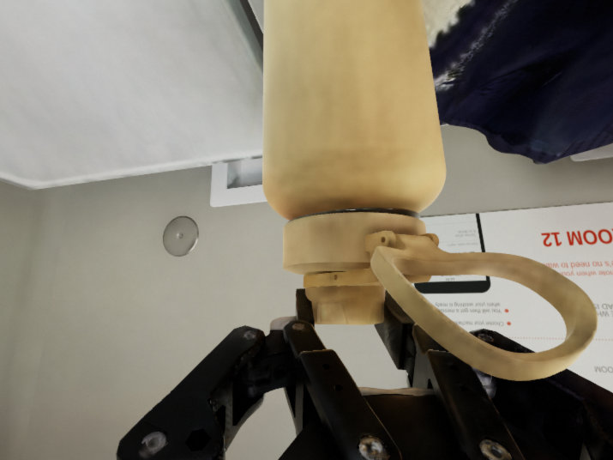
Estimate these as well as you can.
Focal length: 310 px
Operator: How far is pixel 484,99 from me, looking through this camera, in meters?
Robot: Around 0.252 m.
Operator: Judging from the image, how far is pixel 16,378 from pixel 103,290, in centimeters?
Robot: Around 28.6 cm.
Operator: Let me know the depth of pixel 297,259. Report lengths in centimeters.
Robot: Around 13.3 cm.
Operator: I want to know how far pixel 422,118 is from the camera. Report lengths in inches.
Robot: Around 5.1 in.
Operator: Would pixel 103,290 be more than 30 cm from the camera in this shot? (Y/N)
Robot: Y.
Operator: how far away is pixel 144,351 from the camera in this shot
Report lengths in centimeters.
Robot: Around 73.0 cm.
